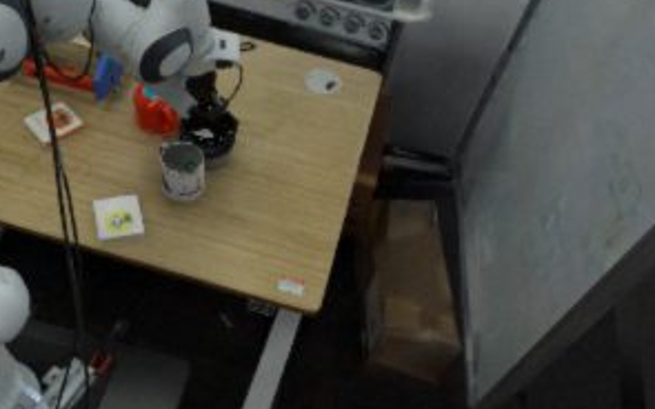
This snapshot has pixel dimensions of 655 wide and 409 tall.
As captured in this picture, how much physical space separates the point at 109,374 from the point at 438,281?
3.809 feet

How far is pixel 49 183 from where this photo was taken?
126.3cm

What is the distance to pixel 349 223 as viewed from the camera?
227.2 centimetres

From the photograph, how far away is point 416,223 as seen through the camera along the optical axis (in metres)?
2.09

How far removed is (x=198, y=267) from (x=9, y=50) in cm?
63.6

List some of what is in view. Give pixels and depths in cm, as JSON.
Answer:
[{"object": "white book", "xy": [112, 216], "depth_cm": 122.2}]

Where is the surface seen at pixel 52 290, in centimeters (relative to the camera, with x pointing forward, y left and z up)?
(195.9, 93.0, -29.0)

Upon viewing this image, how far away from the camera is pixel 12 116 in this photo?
135.8 cm

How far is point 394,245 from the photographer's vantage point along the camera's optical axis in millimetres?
2017

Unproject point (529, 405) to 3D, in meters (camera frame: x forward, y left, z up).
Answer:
(2.029, -0.662, -0.672)

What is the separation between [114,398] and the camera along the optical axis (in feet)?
3.48

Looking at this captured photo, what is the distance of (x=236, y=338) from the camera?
1976mm

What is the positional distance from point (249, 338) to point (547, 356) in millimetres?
955

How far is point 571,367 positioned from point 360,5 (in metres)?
1.40

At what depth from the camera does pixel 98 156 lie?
133.0 cm
